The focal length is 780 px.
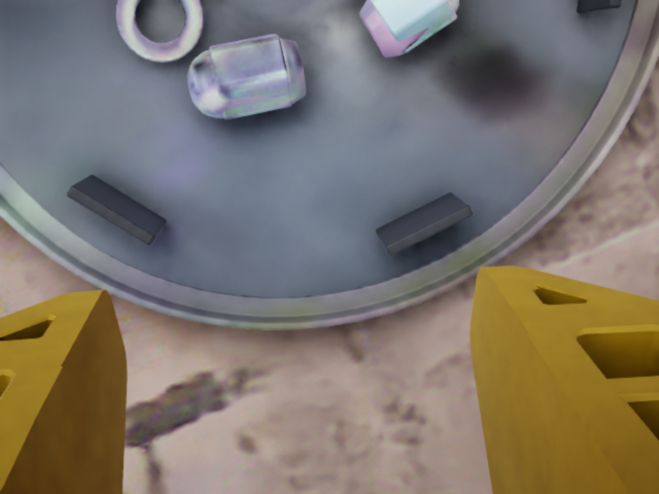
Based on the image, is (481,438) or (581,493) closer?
(581,493)

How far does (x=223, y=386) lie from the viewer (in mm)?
243

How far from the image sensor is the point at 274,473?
0.823 feet

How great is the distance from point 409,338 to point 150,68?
0.365 ft

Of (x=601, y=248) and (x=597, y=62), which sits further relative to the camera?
(x=601, y=248)

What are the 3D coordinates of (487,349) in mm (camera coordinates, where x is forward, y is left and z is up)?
(93, -19, -12)

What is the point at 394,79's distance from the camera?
0.219m

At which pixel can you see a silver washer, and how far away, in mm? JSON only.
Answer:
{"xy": [150, 48], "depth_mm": 209}

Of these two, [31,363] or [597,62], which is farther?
[597,62]

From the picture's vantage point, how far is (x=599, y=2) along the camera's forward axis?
19.6 centimetres

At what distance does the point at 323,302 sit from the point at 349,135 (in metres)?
0.048

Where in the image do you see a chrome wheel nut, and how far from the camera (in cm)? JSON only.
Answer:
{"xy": [222, 78], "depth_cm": 19.6}

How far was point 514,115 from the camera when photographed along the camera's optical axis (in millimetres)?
218

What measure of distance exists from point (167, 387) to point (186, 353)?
13 millimetres

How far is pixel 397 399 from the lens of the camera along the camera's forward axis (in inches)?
9.75

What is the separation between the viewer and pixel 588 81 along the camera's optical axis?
0.215 m

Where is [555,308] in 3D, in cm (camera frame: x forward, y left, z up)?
(8.0, -2.3, -0.6)

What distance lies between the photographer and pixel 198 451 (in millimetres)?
248

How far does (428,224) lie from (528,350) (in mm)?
127
